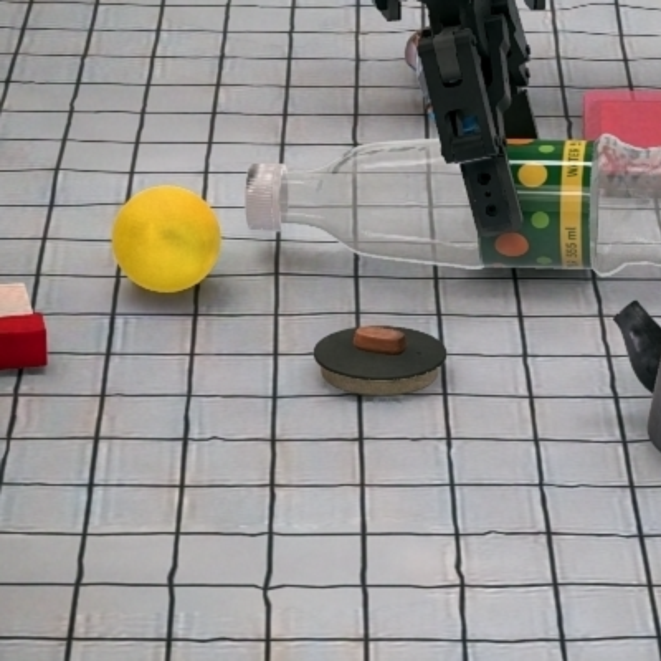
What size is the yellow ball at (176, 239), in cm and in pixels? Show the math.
Actual size ≈ 5.1 cm
Opposite edges: (112, 239), (221, 239)
Size in the image = 221 - 112 = 109 px
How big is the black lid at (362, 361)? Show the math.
Actual size ≈ 5.7 cm
Opposite edges: (316, 361), (444, 361)
Size in the image = 444 - 316 = 128 px
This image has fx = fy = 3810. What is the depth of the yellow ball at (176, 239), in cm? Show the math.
Distance = focal length × actual size / size in the image = 3810 × 5.1 / 109 = 178.3 cm
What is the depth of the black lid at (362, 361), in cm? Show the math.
Distance = focal length × actual size / size in the image = 3810 × 5.7 / 128 = 169.7 cm
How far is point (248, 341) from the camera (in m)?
1.755
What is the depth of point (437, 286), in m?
1.823
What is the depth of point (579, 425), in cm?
167.5
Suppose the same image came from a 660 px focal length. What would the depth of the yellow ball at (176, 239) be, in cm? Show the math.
Distance = focal length × actual size / size in the image = 660 × 5.1 / 109 = 30.9 cm
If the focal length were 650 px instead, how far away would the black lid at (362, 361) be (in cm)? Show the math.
Distance = focal length × actual size / size in the image = 650 × 5.7 / 128 = 28.9 cm
